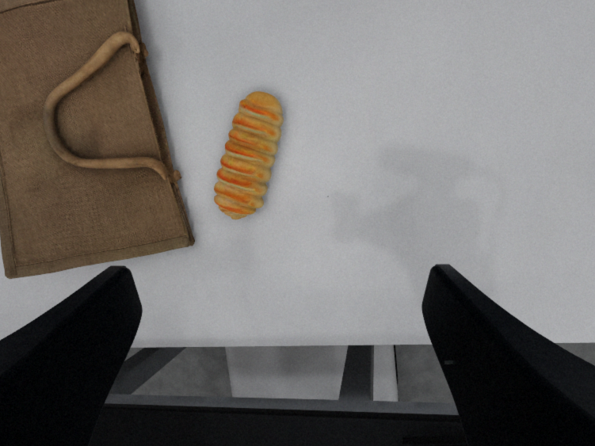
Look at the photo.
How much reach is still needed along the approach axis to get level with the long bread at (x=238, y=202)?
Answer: 30.8 centimeters.
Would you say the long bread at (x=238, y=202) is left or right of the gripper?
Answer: Left.
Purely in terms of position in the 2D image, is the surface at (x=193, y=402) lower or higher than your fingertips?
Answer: Lower.
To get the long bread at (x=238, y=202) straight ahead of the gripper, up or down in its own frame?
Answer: Down.
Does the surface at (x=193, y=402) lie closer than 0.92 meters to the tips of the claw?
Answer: Yes.
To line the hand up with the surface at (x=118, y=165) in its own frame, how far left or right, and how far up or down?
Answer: Left 23.1 centimeters and down 7.8 centimeters.
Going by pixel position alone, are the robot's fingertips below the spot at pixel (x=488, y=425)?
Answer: No.
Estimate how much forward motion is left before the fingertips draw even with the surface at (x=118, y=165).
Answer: 34.7 centimeters.
